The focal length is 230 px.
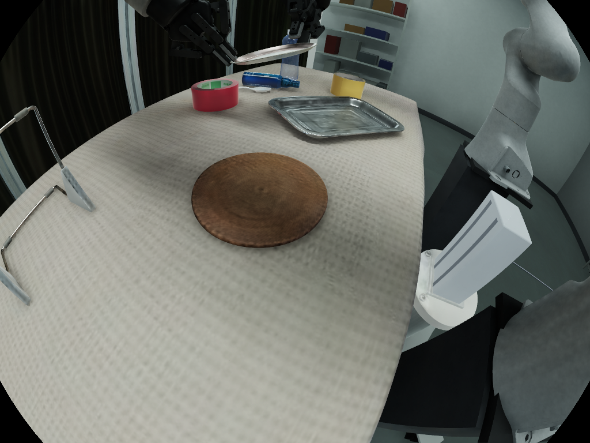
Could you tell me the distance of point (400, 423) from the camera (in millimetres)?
209

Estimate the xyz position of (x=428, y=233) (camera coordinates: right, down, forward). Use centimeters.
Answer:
(38.1, 3.5, 58.5)

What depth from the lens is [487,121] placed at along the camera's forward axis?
1.213 ft

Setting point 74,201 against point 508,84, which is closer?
point 74,201

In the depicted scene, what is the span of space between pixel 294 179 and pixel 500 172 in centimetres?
49.1

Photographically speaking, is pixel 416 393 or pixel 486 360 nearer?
pixel 486 360

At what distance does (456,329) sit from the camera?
0.766 feet

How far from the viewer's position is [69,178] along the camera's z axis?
0.176 metres

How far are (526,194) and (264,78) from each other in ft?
2.422

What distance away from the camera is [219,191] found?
245 mm

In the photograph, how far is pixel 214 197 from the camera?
23.8 cm

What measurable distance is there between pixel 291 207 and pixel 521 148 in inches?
21.22

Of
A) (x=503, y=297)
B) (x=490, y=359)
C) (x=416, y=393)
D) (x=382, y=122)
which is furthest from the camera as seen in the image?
(x=382, y=122)

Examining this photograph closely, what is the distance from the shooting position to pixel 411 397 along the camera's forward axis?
233 millimetres

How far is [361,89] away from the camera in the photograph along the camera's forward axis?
1.767 ft

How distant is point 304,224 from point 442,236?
1.747 ft

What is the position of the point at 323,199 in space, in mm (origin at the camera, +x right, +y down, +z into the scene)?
(32, -25, 256)
